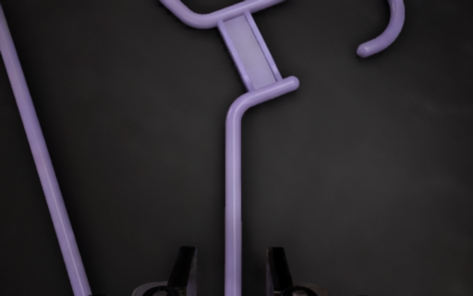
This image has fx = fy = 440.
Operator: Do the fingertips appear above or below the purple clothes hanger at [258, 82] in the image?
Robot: Below
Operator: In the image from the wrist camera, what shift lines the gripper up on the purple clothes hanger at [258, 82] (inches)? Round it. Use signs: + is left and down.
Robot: (-1, -3)
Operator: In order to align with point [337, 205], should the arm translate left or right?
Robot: right
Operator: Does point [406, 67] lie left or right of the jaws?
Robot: right
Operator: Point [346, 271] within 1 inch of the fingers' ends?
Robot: No
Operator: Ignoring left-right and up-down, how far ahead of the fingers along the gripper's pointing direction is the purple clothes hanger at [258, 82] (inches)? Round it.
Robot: 2
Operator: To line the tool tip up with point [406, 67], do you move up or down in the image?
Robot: up
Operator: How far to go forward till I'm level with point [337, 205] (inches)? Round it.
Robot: 1
